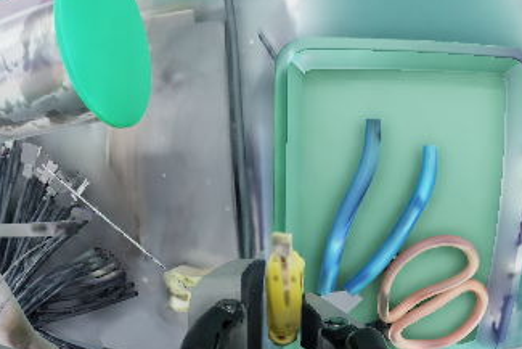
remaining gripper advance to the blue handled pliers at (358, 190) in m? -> approx. 0.054 metres
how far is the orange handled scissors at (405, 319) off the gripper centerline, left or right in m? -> right by 0.082 metres
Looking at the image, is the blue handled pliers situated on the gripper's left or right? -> right
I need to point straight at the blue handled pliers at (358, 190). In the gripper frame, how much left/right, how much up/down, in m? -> right by 0.044 metres, then up by 0.043 metres
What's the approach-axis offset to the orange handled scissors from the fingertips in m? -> approx. 0.057 metres
